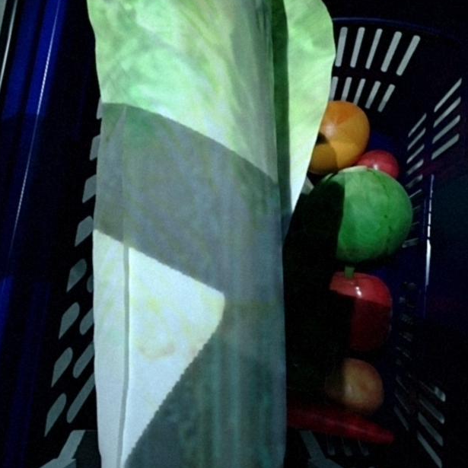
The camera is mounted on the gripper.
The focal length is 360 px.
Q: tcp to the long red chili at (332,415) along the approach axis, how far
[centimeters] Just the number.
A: 19.5
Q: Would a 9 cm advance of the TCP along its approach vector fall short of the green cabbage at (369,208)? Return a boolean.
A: True
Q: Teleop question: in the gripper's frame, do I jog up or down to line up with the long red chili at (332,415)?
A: down
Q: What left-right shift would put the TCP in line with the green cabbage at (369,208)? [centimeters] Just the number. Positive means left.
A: -16.6
